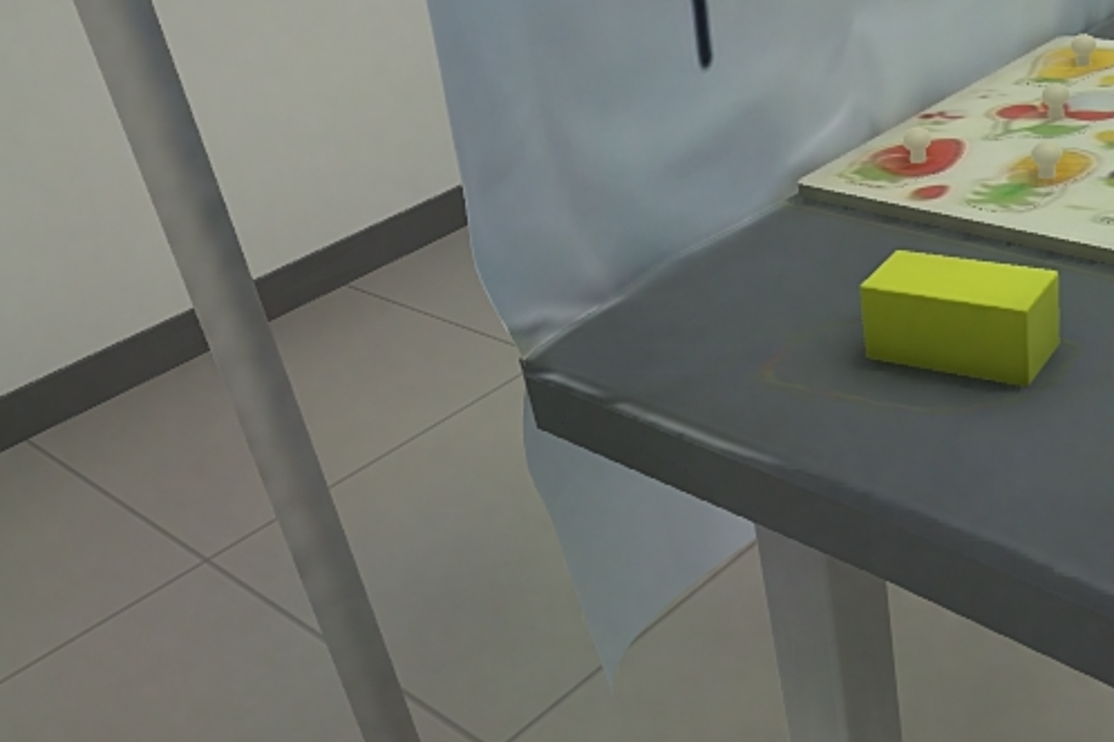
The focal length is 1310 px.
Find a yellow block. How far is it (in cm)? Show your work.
Position in the image: (933, 300)
Opposite edges: (861, 304), (1057, 330)
Size in the image = √((1057 - 861)² + (330 - 304)²) = 198 px
Real size ≈ 6.3 cm
Depth = focal length · real size / size in the image = 1310 · 6.3 / 198 = 41.7 cm
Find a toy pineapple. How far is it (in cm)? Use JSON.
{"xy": [1021, 193], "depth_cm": 52.3}
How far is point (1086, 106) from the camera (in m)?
0.597
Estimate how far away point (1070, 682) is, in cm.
132.1
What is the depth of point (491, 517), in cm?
171.4
